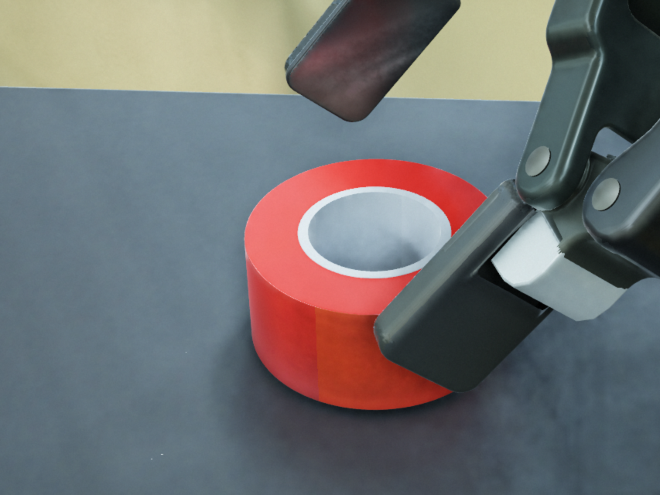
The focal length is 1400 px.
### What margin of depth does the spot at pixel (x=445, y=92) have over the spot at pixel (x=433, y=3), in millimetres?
898mm

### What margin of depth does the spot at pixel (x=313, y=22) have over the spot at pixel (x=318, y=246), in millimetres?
897mm

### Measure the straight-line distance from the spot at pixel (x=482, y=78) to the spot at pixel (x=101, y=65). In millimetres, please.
340mm

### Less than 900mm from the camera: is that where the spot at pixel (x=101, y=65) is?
no

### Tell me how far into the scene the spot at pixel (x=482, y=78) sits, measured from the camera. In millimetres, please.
1186mm

